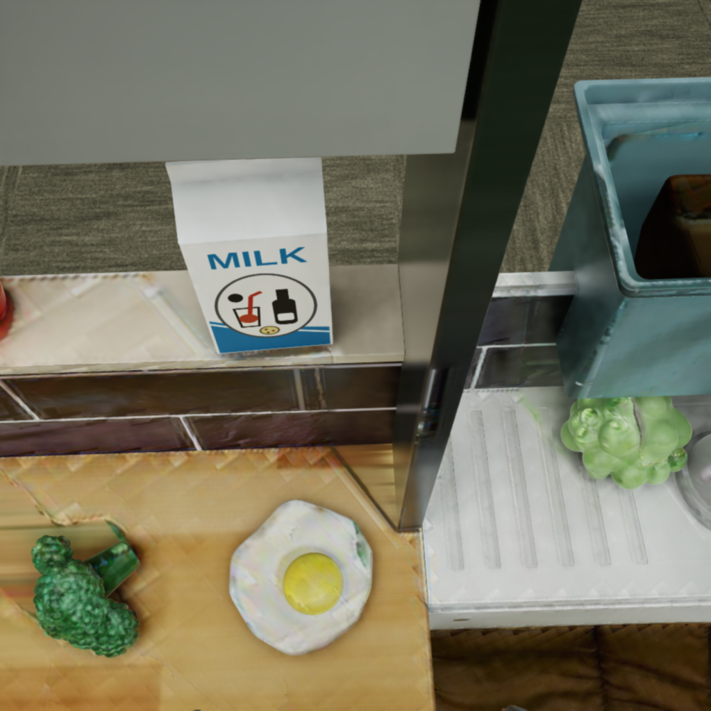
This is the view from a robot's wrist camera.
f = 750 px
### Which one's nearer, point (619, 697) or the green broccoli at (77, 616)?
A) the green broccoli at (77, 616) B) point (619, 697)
A) the green broccoli at (77, 616)

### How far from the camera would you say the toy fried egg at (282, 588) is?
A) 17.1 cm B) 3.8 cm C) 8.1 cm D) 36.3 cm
D) 36.3 cm

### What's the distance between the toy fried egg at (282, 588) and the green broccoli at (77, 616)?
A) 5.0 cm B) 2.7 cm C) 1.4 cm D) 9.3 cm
D) 9.3 cm

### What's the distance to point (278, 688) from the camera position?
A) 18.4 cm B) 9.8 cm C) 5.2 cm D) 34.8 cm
D) 34.8 cm

